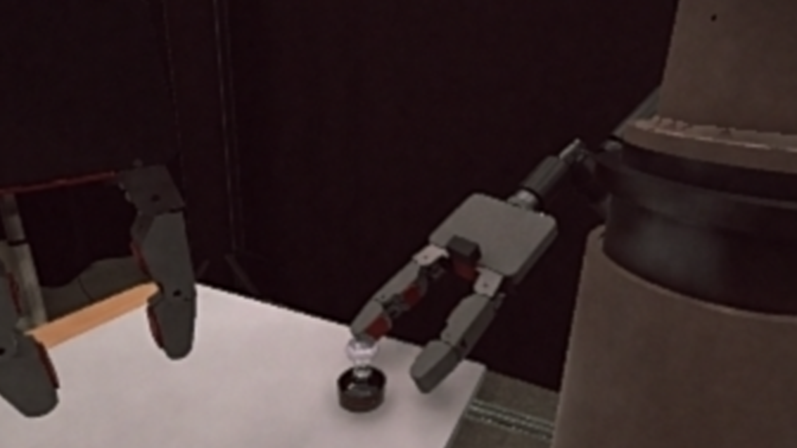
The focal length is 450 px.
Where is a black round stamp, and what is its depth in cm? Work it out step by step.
Position in the image: (364, 385)
Opposite edges: (361, 334), (361, 404)
Apparent size = 404 - 334 = 70 px
Real size ≈ 7.3 cm
Distance = focal length * real size / apparent size = 450 * 7.3 / 70 = 46.9 cm
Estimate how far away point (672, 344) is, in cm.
24.5
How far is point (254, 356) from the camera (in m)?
0.555
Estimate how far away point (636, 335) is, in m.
0.259
